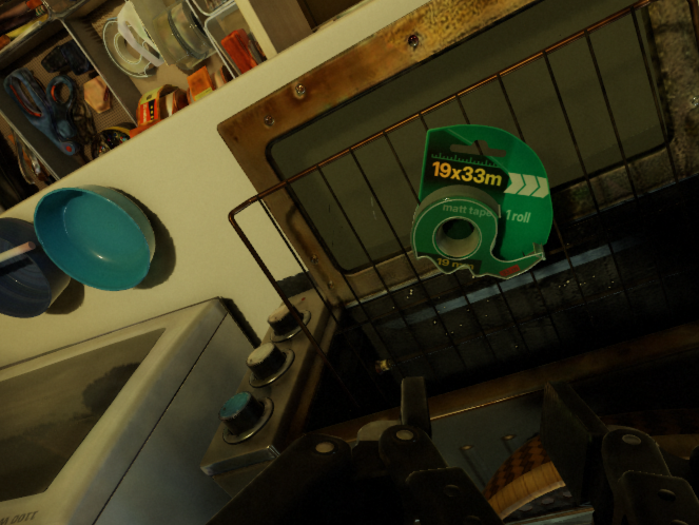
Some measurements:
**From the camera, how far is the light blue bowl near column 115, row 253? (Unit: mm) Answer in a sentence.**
The light blue bowl near column 115, row 253 lies at roughly 608 mm from the camera.

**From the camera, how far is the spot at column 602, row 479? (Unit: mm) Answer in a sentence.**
The spot at column 602, row 479 lies at roughly 117 mm from the camera.

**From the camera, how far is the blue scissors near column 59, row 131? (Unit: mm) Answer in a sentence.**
The blue scissors near column 59, row 131 lie at roughly 757 mm from the camera.

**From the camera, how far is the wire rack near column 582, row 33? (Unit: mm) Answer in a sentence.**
The wire rack near column 582, row 33 lies at roughly 301 mm from the camera.

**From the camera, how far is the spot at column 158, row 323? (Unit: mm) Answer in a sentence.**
The spot at column 158, row 323 lies at roughly 594 mm from the camera.

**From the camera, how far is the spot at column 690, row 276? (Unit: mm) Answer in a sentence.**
The spot at column 690, row 276 lies at roughly 426 mm from the camera.

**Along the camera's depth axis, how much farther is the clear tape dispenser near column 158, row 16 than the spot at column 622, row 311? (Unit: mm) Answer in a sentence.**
The depth of the clear tape dispenser near column 158, row 16 exceeds that of the spot at column 622, row 311 by 166 mm.

